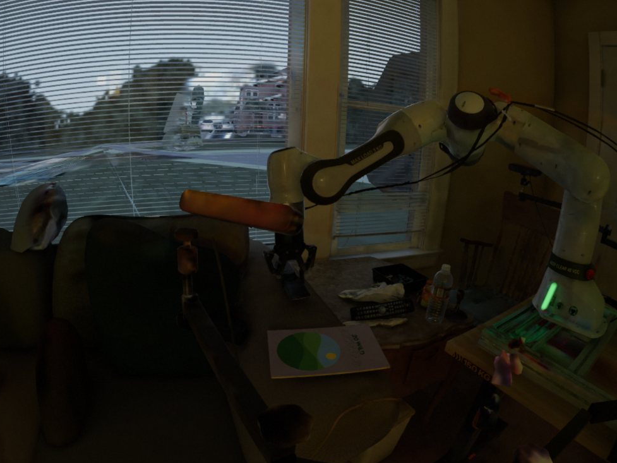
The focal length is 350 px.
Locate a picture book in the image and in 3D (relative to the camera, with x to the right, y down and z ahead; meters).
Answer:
(338,342), at (0.066, 0.232, 0.703)

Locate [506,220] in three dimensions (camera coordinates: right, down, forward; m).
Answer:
(1.029, -0.058, 1.608)

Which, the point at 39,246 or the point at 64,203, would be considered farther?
the point at 64,203

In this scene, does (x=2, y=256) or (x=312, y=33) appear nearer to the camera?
(x=2, y=256)

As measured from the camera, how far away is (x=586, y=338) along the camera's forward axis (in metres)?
0.69

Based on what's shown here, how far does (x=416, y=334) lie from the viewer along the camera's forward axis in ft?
3.29

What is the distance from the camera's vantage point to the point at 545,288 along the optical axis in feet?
2.32

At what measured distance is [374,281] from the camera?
136.6 cm

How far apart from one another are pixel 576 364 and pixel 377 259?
43.69 inches

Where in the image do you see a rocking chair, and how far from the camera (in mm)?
[516, 211], 1576 mm

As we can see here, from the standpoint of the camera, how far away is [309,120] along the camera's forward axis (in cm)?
141.5

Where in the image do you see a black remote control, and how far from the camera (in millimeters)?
(389, 306), 1076 millimeters

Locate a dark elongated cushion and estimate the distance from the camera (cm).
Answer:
[57,367], 60.6 cm

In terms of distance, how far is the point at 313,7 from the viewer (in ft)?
4.14

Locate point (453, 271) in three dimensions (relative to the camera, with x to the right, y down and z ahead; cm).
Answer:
(91.5, 24.7, 206.6)

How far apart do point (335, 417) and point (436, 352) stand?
58.5cm

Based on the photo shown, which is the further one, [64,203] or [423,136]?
[64,203]

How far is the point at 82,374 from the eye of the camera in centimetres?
70.2

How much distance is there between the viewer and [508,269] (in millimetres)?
1566

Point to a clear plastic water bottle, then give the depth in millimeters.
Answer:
(433, 311), 1049 millimeters

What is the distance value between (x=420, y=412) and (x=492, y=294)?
0.66 meters

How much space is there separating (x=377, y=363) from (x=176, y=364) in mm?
543
